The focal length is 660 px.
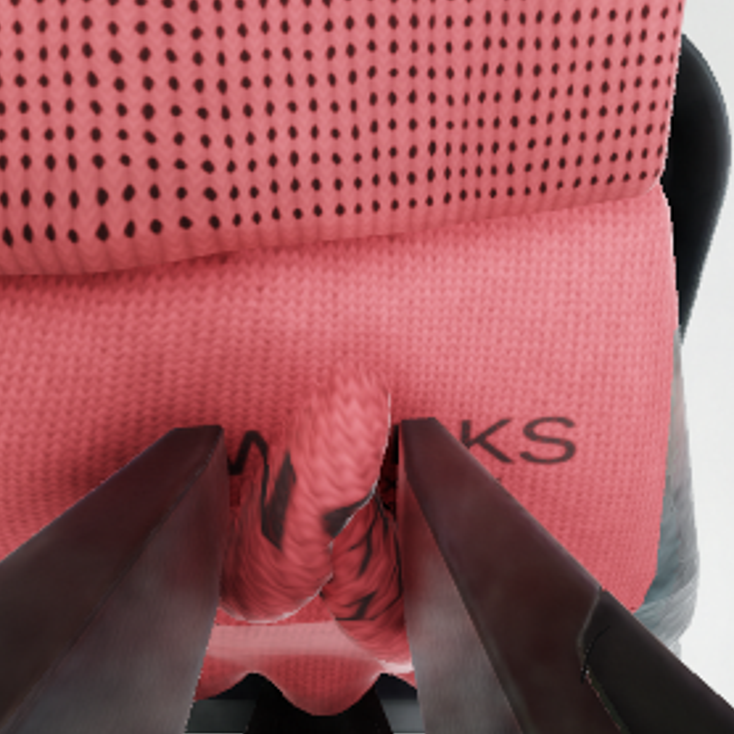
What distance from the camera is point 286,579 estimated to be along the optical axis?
0.070 meters

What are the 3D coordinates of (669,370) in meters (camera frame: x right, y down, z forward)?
(0.038, -0.001, 0.085)

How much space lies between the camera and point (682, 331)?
4.34 inches

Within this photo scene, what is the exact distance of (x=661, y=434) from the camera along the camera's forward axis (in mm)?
86

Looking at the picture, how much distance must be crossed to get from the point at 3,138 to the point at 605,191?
0.211 feet

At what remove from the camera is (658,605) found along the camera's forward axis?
4.09 inches

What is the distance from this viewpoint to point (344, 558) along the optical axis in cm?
7.2

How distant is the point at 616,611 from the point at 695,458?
0.395 m

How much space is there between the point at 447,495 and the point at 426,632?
1.3cm

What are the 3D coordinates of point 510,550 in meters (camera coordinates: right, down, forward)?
(0.011, 0.014, 0.055)

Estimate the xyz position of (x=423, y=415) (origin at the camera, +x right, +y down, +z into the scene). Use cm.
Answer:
(0.7, 0.5, 8.0)

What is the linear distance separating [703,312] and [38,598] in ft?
1.154

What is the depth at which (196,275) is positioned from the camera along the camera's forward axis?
0.069 metres

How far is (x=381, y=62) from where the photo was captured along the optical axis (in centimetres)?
6.1

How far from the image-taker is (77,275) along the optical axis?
69mm

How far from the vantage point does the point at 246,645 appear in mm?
110

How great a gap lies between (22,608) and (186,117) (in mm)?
43
